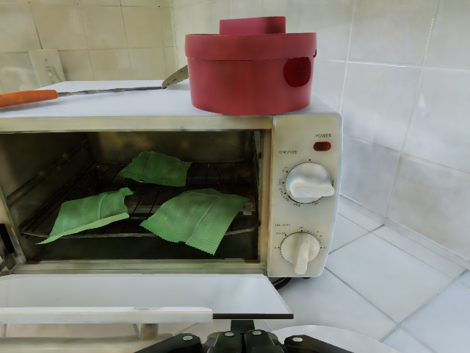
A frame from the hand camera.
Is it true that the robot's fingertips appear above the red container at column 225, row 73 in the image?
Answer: No
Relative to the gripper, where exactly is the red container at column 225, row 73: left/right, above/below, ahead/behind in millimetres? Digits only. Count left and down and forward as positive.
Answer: +11, -180, +29
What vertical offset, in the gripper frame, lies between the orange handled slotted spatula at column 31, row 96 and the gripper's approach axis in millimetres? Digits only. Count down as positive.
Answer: -181
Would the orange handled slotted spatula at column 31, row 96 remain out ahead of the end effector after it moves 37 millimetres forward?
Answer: Yes
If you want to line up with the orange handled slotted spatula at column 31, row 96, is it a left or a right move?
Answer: left
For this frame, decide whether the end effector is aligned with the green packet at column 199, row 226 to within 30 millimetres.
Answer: No
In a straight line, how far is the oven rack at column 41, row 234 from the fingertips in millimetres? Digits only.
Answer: 250
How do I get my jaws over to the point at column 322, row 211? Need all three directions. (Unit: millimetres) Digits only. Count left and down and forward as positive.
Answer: -81, -72, +93
